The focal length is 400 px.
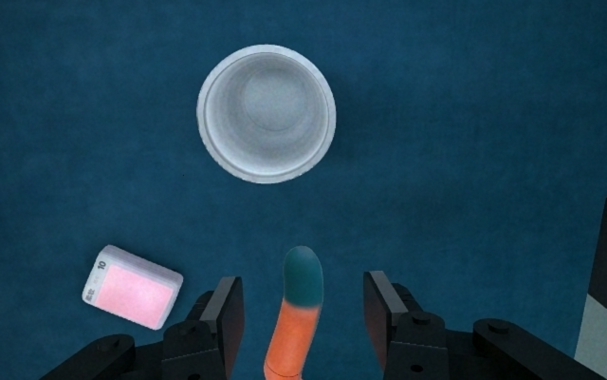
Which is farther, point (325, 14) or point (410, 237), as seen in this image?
point (410, 237)

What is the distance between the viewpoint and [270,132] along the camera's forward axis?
31.2cm

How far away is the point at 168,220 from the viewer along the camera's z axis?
0.354 meters

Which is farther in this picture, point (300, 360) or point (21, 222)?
point (21, 222)

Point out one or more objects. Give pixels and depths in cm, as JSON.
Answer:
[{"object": "orange bent stick", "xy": [289, 339], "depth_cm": 18.0}, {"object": "white container", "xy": [284, 96], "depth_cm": 31.1}]

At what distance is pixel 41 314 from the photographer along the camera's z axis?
1.255 feet

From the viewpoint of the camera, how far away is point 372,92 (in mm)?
323

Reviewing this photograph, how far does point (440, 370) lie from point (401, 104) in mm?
275

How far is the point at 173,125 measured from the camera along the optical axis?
1.074ft

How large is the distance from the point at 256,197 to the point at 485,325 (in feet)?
0.861

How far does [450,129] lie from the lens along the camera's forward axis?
334 mm

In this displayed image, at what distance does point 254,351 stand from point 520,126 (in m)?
0.324

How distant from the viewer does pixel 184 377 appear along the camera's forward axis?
79 mm

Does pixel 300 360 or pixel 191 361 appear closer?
pixel 191 361

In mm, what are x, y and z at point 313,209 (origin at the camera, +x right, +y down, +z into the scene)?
(9, 17, 354)

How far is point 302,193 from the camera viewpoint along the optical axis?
1.145 ft

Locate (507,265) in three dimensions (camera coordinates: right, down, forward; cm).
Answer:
(19.4, 7.2, 37.7)

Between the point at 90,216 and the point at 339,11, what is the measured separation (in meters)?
0.271
